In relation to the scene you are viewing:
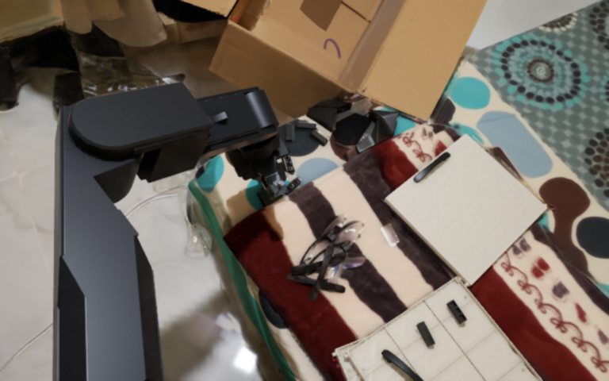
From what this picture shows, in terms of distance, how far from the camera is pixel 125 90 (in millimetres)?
1421

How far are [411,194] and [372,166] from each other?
0.105 metres

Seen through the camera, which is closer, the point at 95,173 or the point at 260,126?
the point at 95,173

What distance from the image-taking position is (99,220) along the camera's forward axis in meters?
0.510

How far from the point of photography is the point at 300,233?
3.244ft

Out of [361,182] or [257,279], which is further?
[361,182]

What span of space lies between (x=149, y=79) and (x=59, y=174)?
1.003m

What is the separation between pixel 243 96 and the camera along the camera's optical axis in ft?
2.419

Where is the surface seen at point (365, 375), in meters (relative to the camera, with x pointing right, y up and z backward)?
(0.107, -0.327, -0.872)

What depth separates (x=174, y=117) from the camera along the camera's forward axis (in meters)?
0.611

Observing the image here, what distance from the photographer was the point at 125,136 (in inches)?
22.06

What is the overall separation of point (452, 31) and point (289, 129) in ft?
1.657

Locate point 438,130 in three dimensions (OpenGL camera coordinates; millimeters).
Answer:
(309, 138, -1139)

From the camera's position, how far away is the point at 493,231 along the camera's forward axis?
1.037 meters

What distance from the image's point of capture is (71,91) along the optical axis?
1.437m

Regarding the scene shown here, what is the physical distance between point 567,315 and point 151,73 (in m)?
1.240

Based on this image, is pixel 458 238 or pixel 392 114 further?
pixel 392 114
